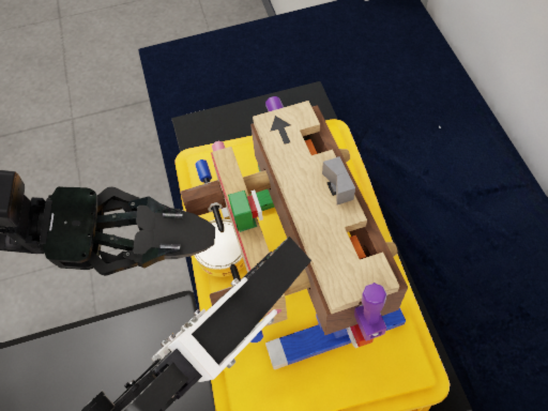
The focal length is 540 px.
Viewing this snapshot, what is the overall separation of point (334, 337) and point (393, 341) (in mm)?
75

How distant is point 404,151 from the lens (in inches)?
37.98

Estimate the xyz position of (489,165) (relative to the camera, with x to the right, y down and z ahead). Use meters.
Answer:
(0.375, -0.070, 0.941)

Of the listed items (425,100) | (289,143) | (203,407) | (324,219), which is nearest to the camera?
(324,219)

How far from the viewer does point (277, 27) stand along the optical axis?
1146mm

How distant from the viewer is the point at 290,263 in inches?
16.37

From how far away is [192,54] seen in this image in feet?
3.663

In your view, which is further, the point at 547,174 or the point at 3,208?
the point at 547,174

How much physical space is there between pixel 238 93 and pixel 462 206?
18.44 inches

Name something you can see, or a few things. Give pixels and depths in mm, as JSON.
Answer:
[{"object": "blue-handled black rod", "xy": [203, 167], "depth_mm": 675}, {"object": "wooden board", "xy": [299, 191], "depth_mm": 597}, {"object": "blue trestle", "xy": [304, 348], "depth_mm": 657}, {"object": "green block", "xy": [244, 221], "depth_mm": 568}, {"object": "purple toy", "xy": [375, 292], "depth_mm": 479}]

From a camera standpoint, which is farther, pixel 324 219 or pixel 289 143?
pixel 289 143

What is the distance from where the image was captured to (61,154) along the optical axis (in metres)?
1.959

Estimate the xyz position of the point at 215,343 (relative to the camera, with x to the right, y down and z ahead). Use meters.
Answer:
(-0.037, 0.088, 0.347)

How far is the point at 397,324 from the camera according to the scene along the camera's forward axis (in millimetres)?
671

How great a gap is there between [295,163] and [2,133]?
176.5 centimetres

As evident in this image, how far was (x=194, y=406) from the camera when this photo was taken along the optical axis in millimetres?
1229

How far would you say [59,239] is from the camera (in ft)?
1.807

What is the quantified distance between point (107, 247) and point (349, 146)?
3.763ft
